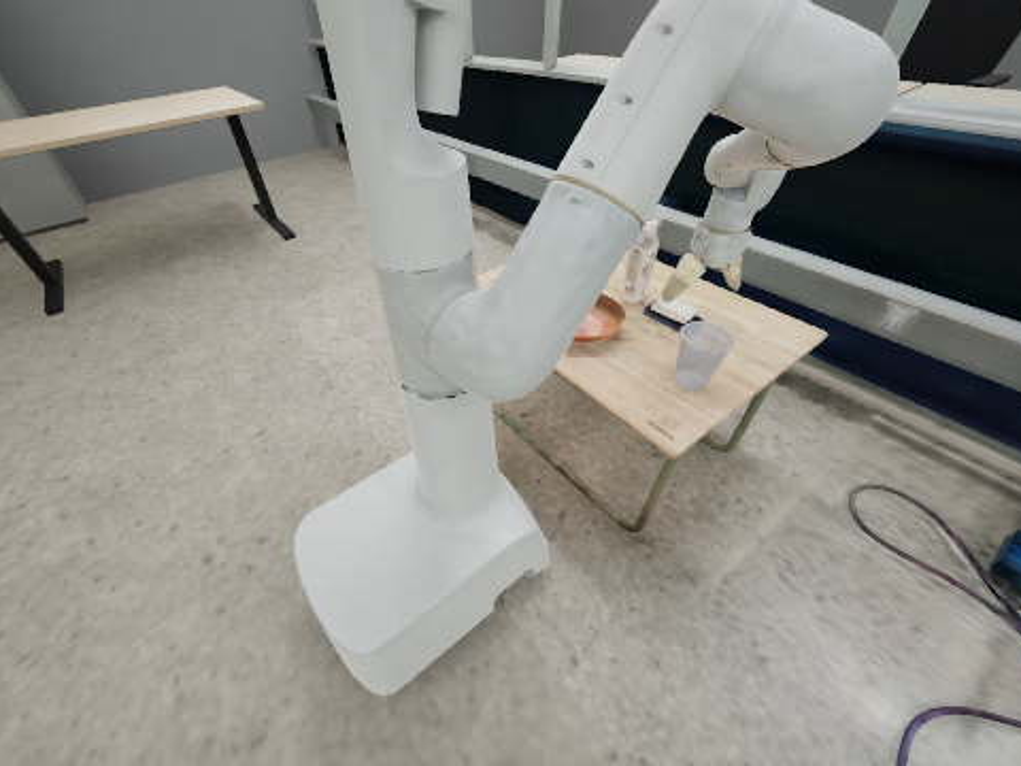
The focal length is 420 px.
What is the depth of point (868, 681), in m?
0.908
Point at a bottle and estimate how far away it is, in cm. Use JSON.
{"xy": [639, 264], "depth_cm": 110.4}
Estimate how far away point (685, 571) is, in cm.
109.4
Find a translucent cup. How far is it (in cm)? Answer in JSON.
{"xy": [692, 375], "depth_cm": 89.6}
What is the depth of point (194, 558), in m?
1.195
